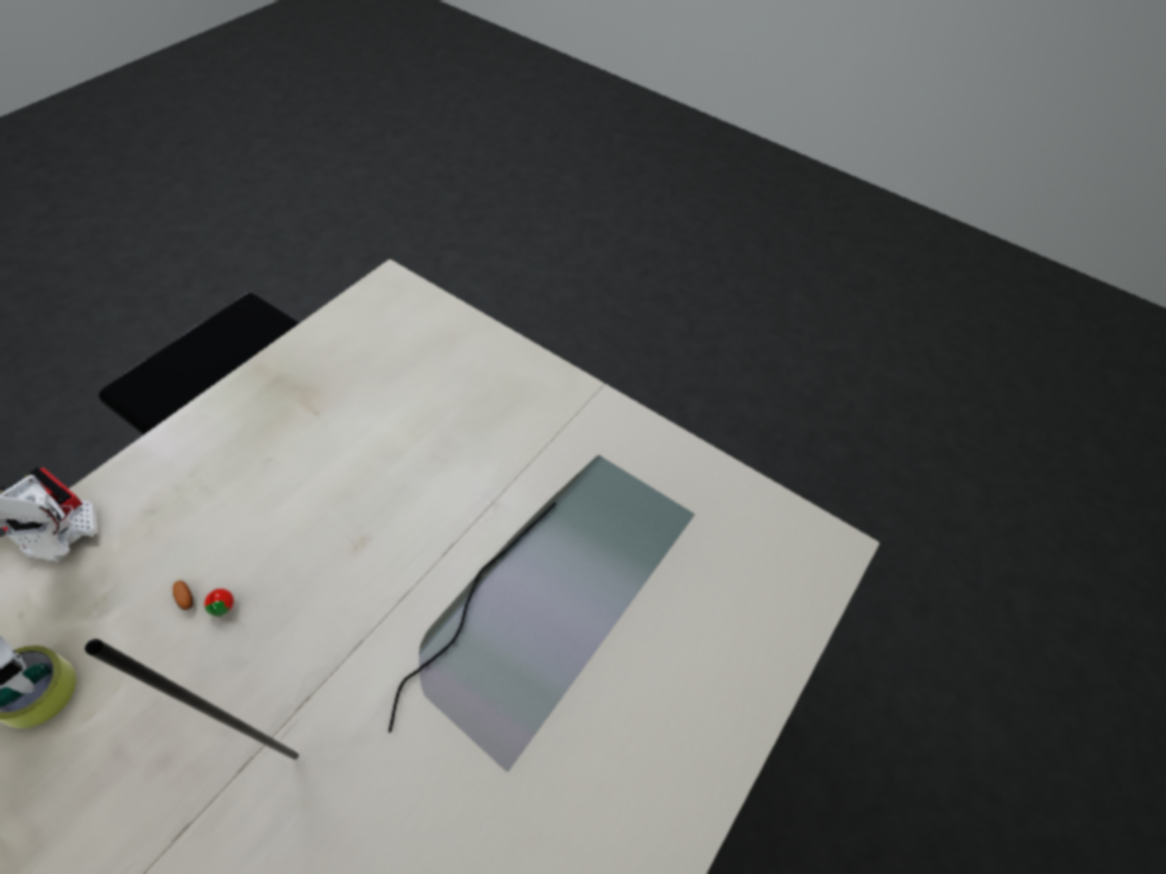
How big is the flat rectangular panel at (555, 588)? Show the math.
Physical size ≈ 49.6 cm
Endpoints: (456, 725), (636, 478)
Size in pixels = sqrt((636 - 456)^2 + (725 - 478)^2) = 306 px
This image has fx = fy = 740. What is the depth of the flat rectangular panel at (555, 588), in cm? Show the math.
Distance from the camera = focal length * physical size / size in pixels = 740 * 49.6 / 306 = 119.9 cm
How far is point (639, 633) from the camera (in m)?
1.130
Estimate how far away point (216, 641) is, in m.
1.081
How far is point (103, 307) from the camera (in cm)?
245.3
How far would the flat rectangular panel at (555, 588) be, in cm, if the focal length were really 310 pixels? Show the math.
Distance from the camera = focal length * physical size / size in pixels = 310 * 49.6 / 306 = 50.2 cm
